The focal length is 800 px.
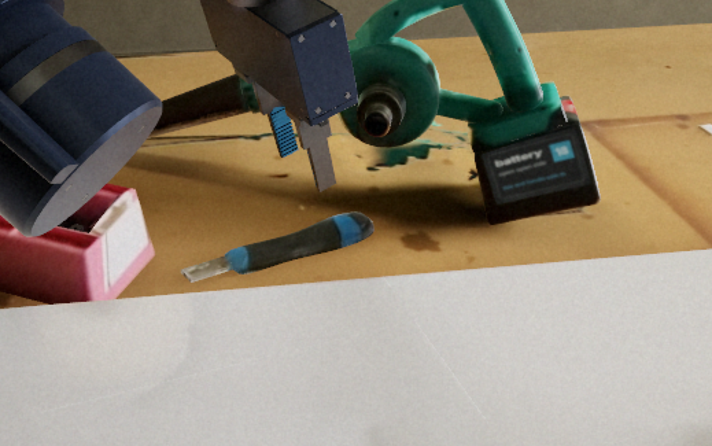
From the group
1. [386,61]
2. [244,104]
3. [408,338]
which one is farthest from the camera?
[244,104]

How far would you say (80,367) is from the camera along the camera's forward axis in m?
0.576

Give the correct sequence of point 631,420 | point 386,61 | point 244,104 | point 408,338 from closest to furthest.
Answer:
point 631,420 → point 408,338 → point 386,61 → point 244,104

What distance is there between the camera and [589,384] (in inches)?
23.17

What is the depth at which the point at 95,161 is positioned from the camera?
296mm

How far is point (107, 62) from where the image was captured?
301mm

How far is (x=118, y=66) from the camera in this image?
0.306 m

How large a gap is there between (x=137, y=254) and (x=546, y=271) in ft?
1.168

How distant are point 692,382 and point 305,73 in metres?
0.364

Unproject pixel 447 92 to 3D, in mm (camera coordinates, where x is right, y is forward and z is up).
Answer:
(90, 782, 128)

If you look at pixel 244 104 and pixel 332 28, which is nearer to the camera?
pixel 332 28

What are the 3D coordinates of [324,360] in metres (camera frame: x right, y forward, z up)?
(-0.023, 0.595, -0.101)

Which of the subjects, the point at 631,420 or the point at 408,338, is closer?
the point at 631,420

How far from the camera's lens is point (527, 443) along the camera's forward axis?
53.9cm

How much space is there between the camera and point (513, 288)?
67.9 centimetres

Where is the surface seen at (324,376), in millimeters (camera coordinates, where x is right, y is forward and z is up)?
(-23, 581, -111)

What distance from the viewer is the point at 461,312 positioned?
25.57 inches

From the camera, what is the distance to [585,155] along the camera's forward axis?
750 mm

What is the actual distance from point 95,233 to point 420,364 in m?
0.268

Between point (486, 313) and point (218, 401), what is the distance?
226mm

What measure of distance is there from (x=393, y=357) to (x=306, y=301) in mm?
91

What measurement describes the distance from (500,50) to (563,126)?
0.305ft
